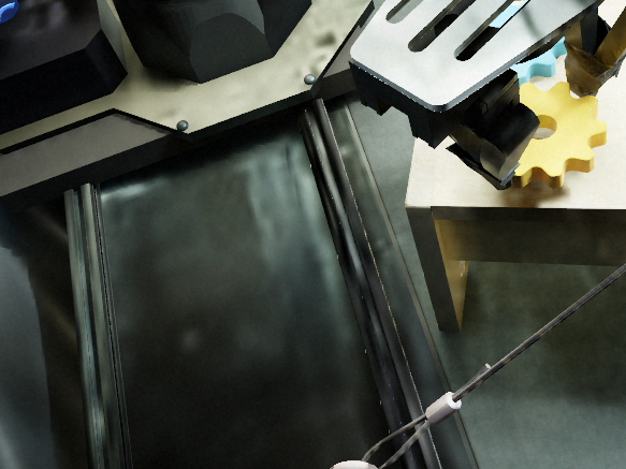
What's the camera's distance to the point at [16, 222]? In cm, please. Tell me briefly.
The depth is 73.5 centimeters.
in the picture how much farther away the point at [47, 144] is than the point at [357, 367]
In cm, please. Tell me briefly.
Something like 10.6 centimeters.
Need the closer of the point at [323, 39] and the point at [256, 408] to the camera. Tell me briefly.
The point at [256, 408] is the nearer one.
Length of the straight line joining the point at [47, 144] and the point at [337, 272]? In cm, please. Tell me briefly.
Somewhere around 22.8 centimeters.
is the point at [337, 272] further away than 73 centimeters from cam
No
